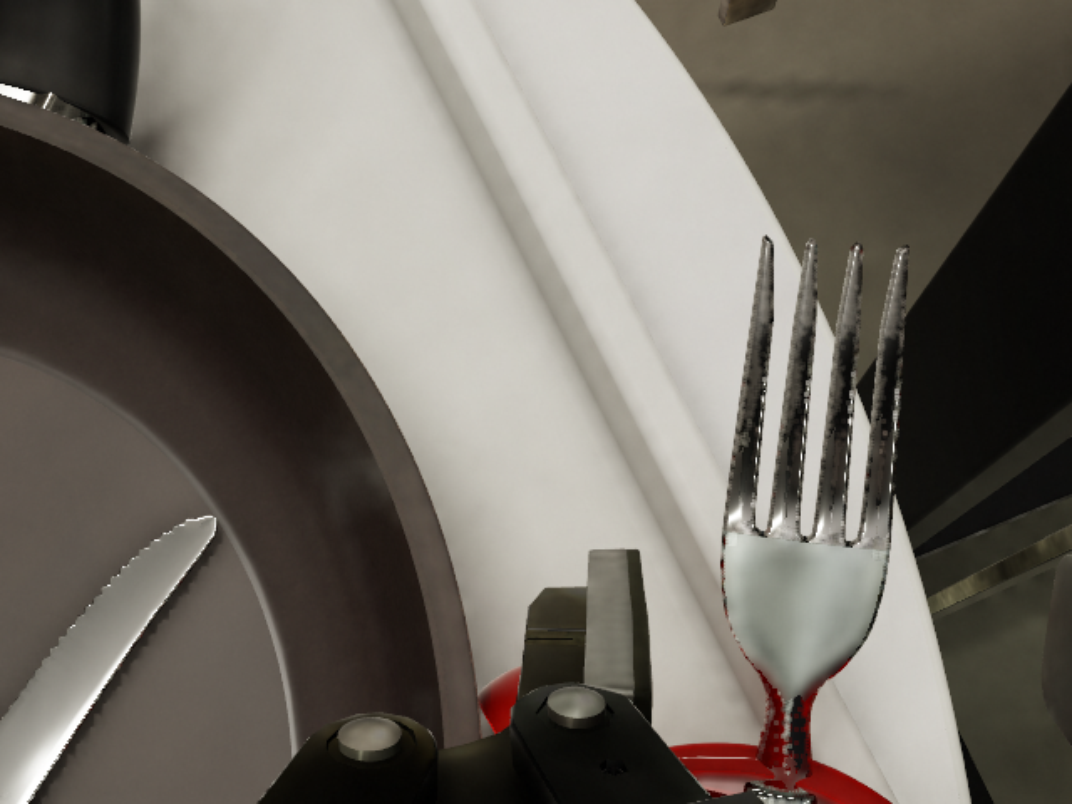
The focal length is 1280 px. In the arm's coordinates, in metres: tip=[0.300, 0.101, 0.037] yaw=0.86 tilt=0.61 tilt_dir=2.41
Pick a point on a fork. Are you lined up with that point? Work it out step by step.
Fork: at (781, 587)
Spot straight below the gripper: (793, 641)
Error right in the picture ≈ -0.002 m
Error up in the picture ≈ 0.007 m
Picture right, in the arm's axes = (cos(yaw), sin(yaw)) = (cos(0.86), sin(0.86)) = (0.652, 0.758)
Picture up, in the arm's axes = (-sin(yaw), cos(yaw)) = (-0.758, 0.652)
Move = error right × picture right + error up × picture up = -0.002 × (0.652, 0.758) + 0.007 × (-0.758, 0.652) = (-0.007, 0.003) m
Target = tip + move = (0.300, 0.101) + (-0.007, 0.003) = (0.293, 0.104) m
Length of the move = √((-0.007)² + 0.003²) = 0.008 m
Lined up (within 0.02 m)? 0.008 < 0.02, so yes
